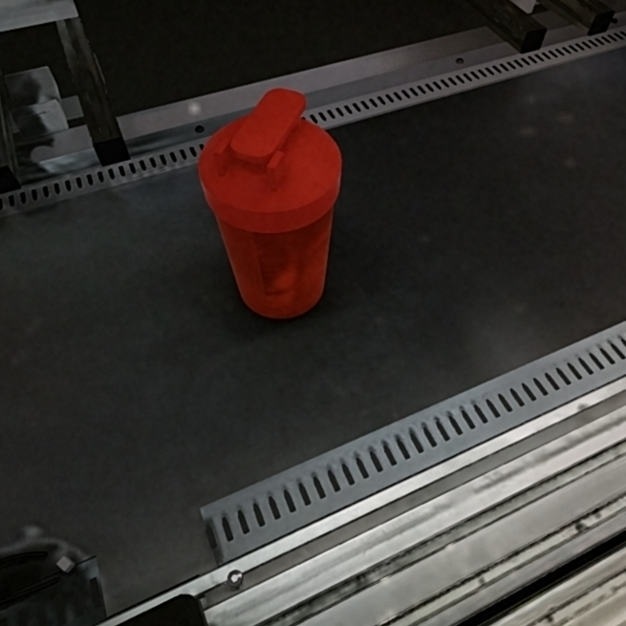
The camera is separated from the red shaker bottle seen at <264, 215> by 12.1 inches.
The camera is separated from the surface at <29, 512> by 13.5 inches.
The camera is separated from the surface at <615, 220> by 19.3 inches.
